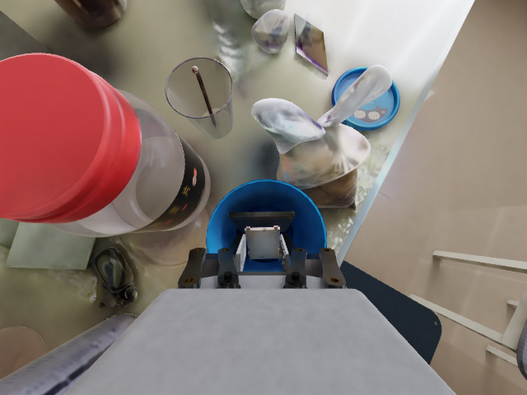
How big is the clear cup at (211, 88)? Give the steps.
Actual size ≈ 8.5 cm
Endpoints: (187, 118), (227, 70)
Size in pixels = sqrt((227 - 187)^2 + (118 - 70)^2) = 62 px
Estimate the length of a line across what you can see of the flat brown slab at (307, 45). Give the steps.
Actual size ≈ 5.3 cm
Endpoints: (295, 47), (324, 43)
Size in pixels = sqrt((324 - 295)^2 + (47 - 43)^2) = 29 px
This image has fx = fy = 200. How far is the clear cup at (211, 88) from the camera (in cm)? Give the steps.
Depth = focal length * actual size / size in pixels = 200 * 8.5 / 62 = 27.4 cm
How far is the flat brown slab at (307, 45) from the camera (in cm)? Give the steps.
Depth = focal length * actual size / size in pixels = 200 * 5.3 / 29 = 36.6 cm
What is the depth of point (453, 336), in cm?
98.6
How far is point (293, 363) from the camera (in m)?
0.051
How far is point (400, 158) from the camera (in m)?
1.132
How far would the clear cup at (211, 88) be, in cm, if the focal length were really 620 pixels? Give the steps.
Depth = focal length * actual size / size in pixels = 620 * 8.5 / 62 = 85.0 cm
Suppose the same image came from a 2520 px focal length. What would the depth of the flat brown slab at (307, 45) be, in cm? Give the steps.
Depth = focal length * actual size / size in pixels = 2520 * 5.3 / 29 = 460.6 cm
